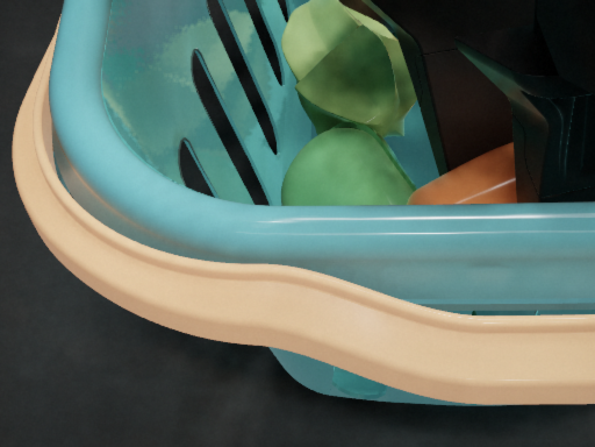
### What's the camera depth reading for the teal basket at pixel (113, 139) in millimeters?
approx. 179mm

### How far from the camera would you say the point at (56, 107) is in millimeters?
approx. 185mm

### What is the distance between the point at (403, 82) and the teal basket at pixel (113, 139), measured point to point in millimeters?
approx. 148mm

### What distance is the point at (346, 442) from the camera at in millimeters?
approx. 280mm

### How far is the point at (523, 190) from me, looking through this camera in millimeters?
approx. 216mm

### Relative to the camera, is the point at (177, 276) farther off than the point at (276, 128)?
no

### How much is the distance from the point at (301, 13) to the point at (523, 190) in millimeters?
approx. 145mm

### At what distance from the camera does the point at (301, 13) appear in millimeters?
approx. 336mm

